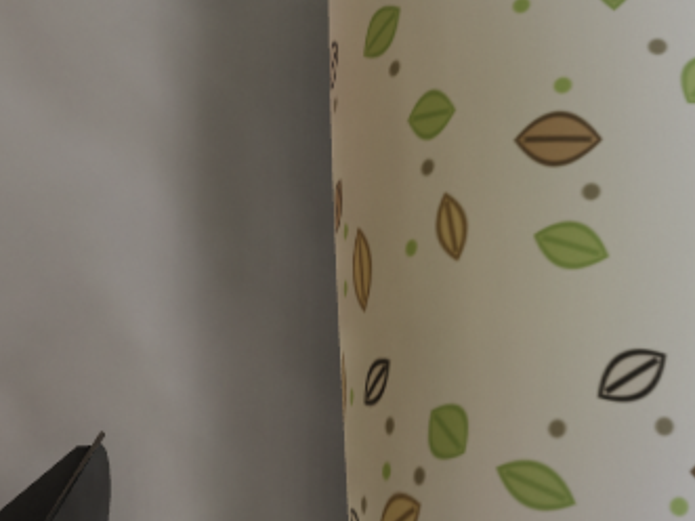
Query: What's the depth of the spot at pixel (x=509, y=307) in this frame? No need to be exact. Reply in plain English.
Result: Somewhere near 14 centimeters.
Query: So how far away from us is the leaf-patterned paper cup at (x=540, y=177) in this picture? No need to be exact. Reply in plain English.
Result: The depth is 14 centimeters.
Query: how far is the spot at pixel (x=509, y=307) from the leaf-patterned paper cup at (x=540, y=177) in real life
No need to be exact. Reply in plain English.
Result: About 1 centimeter apart.
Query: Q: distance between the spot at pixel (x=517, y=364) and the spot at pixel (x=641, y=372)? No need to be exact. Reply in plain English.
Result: 1 centimeter
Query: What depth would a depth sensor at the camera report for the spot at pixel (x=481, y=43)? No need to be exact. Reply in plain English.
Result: It's roughly 14 centimeters from the lens.
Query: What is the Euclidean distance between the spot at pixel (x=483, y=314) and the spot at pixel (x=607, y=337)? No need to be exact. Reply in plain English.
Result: My estimate is 1 centimeter.
